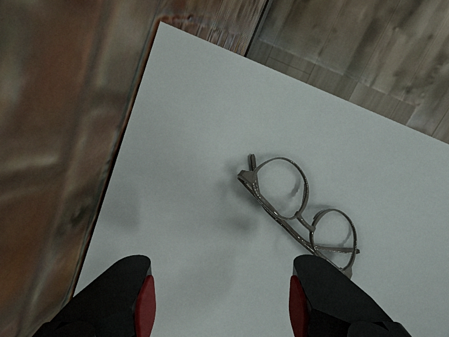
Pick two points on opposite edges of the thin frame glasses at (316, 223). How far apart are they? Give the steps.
Actual span ≈ 13.9 cm
Edge pixels: (250, 156), (354, 262)
Apparent span = √((354 - 250)² + (262 - 156)²) = 148 px
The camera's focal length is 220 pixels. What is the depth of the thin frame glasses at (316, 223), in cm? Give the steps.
Distance = focal length · actual span / apparent span = 220 · 13.9 / 148 = 20.7 cm
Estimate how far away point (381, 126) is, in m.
0.19
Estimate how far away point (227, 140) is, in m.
0.21
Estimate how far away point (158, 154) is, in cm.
21.5
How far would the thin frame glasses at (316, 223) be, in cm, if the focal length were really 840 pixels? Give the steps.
Distance = focal length · actual span / apparent span = 840 · 13.9 / 148 = 78.9 cm
